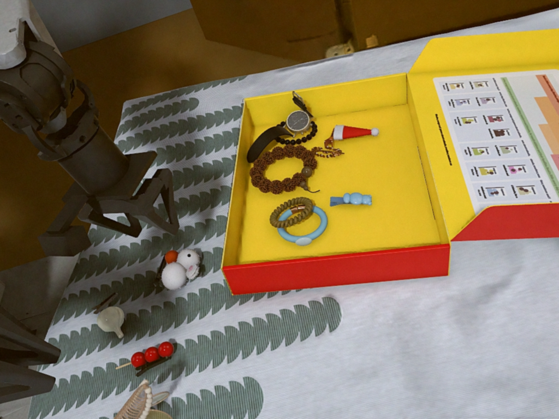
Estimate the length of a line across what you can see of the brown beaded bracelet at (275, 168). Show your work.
Physical span ≈ 9.7 cm
Edges: (250, 170), (315, 167)
Span in the image = √((315 − 250)² + (170 − 167)²) = 65 px
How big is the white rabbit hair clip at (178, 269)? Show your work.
Physical span ≈ 5.8 cm
Edges: (170, 290), (187, 248)
Span in the image = √((187 − 170)² + (290 − 248)²) = 45 px
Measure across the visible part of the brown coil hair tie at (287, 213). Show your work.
Physical span ≈ 6.2 cm
Edges: (270, 223), (311, 201)
Span in the image = √((311 − 270)² + (223 − 201)²) = 47 px
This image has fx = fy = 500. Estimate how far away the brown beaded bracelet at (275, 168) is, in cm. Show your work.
Depth = focal length × physical span / span in the image = 500 × 9.7 / 65 = 74.6 cm
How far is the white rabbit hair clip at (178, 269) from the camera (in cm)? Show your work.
Depth = focal length × physical span / span in the image = 500 × 5.8 / 45 = 64.4 cm
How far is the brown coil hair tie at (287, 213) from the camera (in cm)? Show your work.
Depth = focal length × physical span / span in the image = 500 × 6.2 / 47 = 66.0 cm
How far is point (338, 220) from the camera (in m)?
0.660
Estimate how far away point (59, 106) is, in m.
0.490
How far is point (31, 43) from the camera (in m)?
0.460
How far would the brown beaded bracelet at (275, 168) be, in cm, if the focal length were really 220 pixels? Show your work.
Depth = focal length × physical span / span in the image = 220 × 9.7 / 65 = 32.8 cm
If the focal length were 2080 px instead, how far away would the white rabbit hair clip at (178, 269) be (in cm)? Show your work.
Depth = focal length × physical span / span in the image = 2080 × 5.8 / 45 = 268.1 cm
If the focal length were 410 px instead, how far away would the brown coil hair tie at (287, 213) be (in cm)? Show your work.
Depth = focal length × physical span / span in the image = 410 × 6.2 / 47 = 54.1 cm
